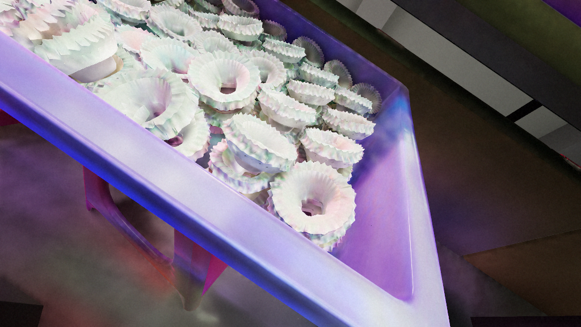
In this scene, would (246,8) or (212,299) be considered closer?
(246,8)

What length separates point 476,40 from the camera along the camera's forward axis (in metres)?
0.522

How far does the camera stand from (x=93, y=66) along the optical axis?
14.2cm

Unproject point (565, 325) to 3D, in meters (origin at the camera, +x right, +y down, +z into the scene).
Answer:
(0.823, 0.484, 0.565)

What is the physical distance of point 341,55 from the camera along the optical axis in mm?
349

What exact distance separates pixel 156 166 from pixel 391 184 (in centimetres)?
16.5

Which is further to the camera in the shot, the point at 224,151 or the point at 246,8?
the point at 246,8

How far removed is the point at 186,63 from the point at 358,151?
22.0cm

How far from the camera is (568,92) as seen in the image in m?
0.513

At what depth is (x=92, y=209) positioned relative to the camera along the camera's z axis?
48.1cm

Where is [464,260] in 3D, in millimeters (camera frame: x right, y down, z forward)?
(884, 492, 961)

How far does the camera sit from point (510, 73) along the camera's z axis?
53.4 centimetres

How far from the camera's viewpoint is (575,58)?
326mm

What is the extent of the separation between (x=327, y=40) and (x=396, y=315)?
1.286 feet

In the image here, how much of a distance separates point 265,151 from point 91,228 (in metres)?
0.595

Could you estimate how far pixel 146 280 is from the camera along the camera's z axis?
44.4cm

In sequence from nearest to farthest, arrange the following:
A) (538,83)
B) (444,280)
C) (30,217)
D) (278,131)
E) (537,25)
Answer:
(278,131) < (537,25) < (30,217) < (538,83) < (444,280)

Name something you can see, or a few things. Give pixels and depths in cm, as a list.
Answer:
- purple stand (196, 267): 31.5 cm
- white serrated ring (174, 100): 12.8 cm
